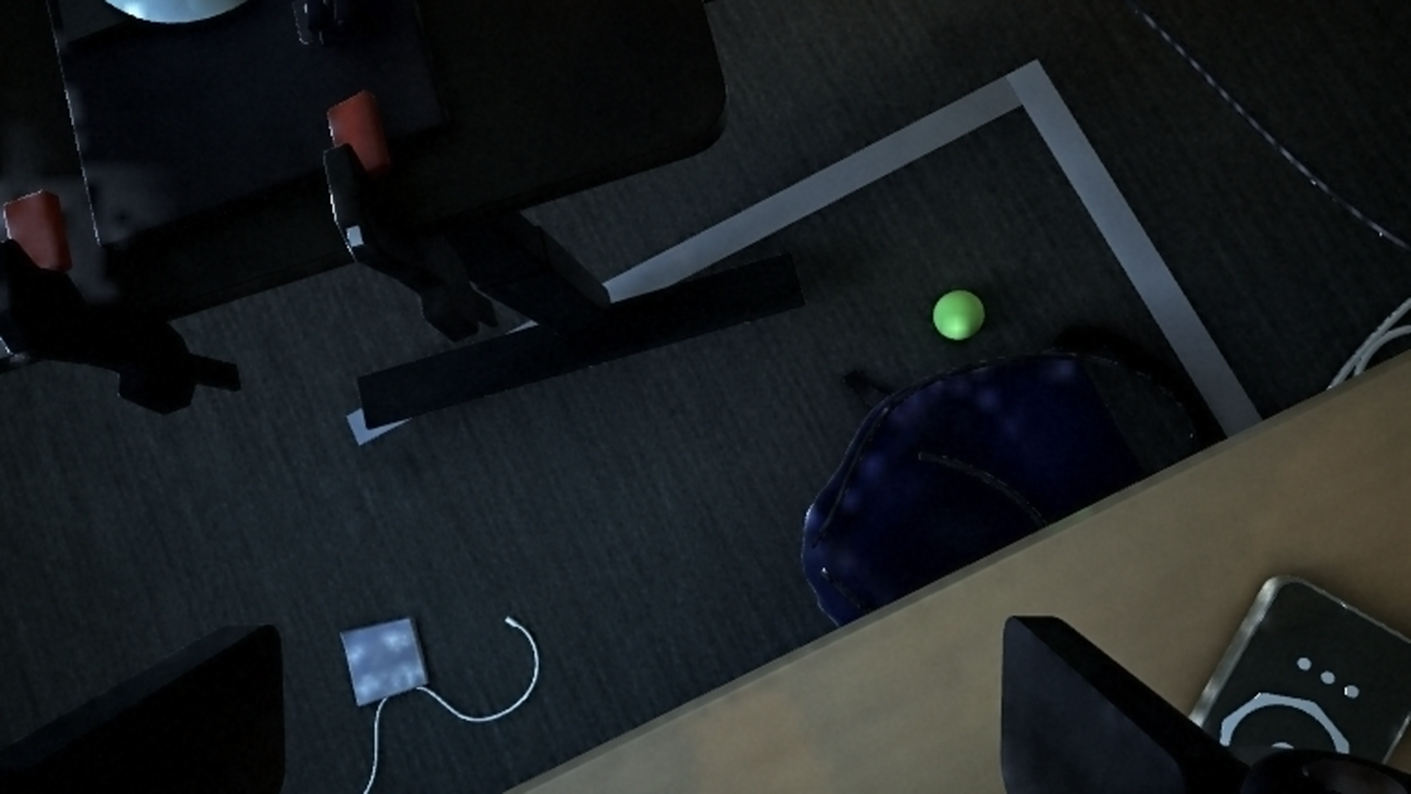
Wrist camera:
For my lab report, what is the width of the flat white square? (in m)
Around 0.112 meters across.

